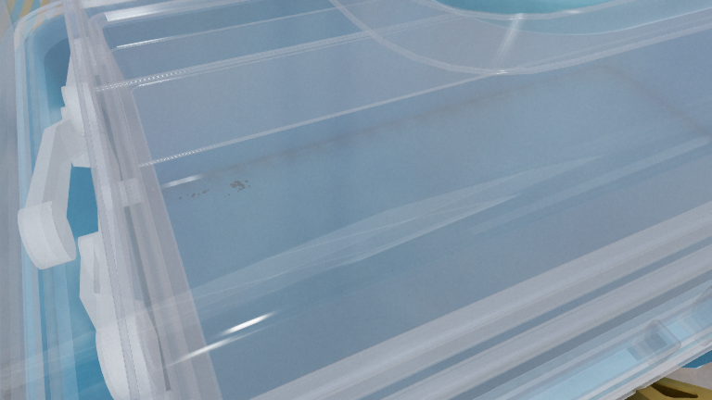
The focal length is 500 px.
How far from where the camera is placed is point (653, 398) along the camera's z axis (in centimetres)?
7.8

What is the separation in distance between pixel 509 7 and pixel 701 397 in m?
0.067

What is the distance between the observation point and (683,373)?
257 mm

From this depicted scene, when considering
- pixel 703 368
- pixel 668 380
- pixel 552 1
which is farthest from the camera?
pixel 703 368

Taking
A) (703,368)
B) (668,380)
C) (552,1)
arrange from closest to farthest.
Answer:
(552,1) → (668,380) → (703,368)

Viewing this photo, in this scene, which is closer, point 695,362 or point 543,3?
point 543,3

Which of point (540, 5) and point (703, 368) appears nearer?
point (540, 5)

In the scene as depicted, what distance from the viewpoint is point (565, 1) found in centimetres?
6.5

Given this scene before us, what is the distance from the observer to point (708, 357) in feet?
0.311

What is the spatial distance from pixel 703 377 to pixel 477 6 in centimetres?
27.4

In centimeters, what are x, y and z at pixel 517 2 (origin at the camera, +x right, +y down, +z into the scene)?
(2.1, -2.6, 6.6)

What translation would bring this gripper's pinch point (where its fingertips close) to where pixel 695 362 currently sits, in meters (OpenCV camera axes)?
(0.069, -0.003, 0.003)

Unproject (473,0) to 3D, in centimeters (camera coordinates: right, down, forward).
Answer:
(1.6, -2.7, 6.9)

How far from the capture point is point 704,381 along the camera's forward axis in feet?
0.836

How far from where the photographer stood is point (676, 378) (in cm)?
25.5

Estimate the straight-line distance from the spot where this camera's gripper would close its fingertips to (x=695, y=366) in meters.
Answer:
0.070

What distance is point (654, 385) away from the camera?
0.278 ft

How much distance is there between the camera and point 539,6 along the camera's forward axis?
6.6cm

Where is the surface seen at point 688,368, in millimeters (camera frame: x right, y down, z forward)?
(172, 87, 259)

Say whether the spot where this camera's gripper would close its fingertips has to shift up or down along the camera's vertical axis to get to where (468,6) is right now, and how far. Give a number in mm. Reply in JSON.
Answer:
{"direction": "up", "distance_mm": 62}

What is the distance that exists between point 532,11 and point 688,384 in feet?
0.220

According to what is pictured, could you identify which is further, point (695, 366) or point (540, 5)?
point (695, 366)

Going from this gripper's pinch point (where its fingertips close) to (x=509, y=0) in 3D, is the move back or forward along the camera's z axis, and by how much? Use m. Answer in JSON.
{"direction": "back", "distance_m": 0.029}

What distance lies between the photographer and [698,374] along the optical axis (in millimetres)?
257

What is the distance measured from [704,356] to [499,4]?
0.258 ft
